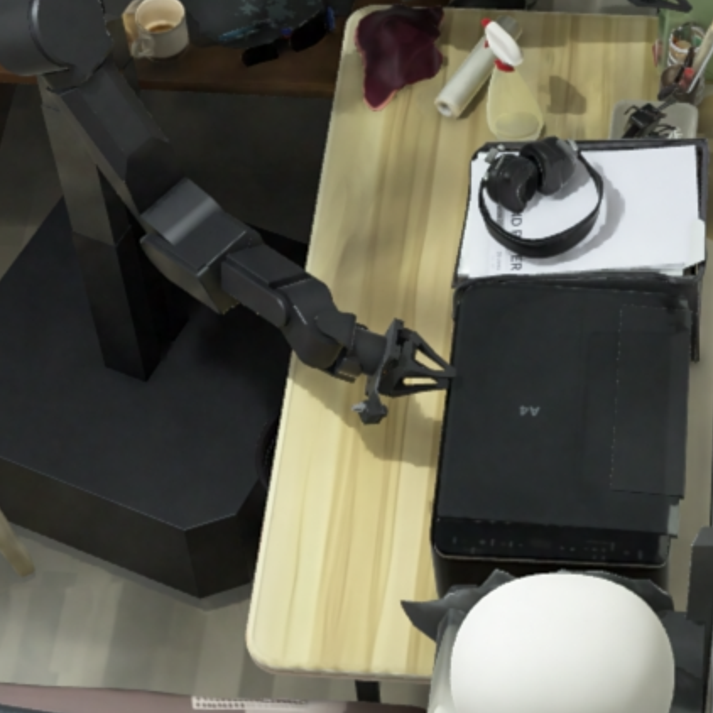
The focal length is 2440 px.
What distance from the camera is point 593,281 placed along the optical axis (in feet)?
10.820

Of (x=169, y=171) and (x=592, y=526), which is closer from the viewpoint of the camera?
(x=592, y=526)

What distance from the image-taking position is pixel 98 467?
397.3cm

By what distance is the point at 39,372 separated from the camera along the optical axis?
13.447 feet

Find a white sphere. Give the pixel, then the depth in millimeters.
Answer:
(570, 666), 2610 millimeters

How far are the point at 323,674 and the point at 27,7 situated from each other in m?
0.936

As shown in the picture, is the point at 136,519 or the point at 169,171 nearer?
the point at 169,171

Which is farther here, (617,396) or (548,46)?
(548,46)

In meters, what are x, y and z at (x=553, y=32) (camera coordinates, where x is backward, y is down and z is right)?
(-3.808, -0.505, 0.307)

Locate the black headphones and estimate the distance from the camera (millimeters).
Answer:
(517, 173), 3340 millimeters

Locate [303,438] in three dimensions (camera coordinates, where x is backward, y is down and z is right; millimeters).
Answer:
(-3373, 113, -74)

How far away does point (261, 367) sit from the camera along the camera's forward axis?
407.4 centimetres

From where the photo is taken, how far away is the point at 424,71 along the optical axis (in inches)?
148.29

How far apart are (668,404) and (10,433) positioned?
1.298 meters

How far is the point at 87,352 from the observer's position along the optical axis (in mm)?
4118

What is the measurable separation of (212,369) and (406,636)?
101.7cm

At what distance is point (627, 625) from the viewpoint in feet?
8.679

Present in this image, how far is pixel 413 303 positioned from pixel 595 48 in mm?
568

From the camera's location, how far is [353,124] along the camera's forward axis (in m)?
3.719
